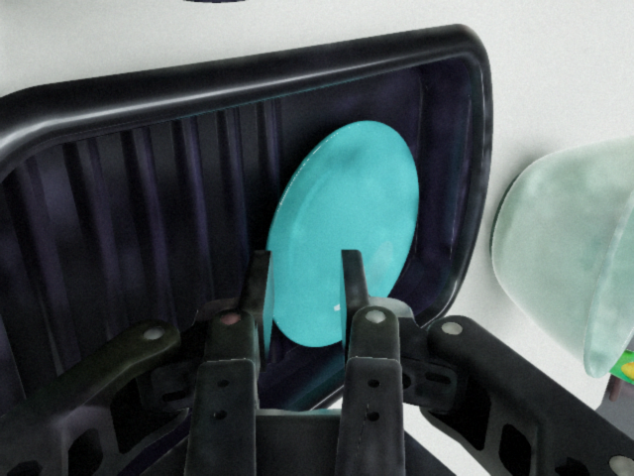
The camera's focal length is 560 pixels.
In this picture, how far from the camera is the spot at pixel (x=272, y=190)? Approximately 0.217 metres.
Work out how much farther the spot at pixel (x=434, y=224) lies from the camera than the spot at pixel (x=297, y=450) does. It's 0.194 metres farther away.
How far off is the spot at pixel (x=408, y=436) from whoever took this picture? Maybe 0.110 metres.
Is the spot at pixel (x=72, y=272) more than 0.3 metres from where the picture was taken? Nope.
